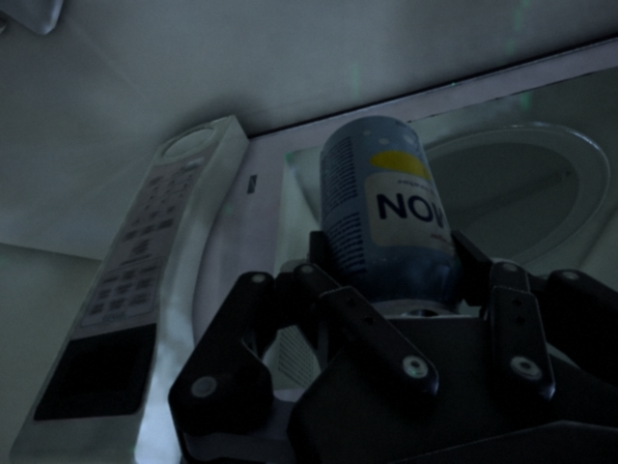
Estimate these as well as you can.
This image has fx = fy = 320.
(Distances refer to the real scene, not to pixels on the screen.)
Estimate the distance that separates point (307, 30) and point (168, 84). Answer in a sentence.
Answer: My estimate is 14.9 cm.
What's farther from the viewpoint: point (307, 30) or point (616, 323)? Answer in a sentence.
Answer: That would be point (307, 30).
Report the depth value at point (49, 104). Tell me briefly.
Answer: Estimated at 33.9 cm.
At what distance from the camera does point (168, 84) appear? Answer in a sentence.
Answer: Point (168, 84) sits about 32.1 cm away.
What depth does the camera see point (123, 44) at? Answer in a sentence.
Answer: It's roughly 29.3 cm from the lens.
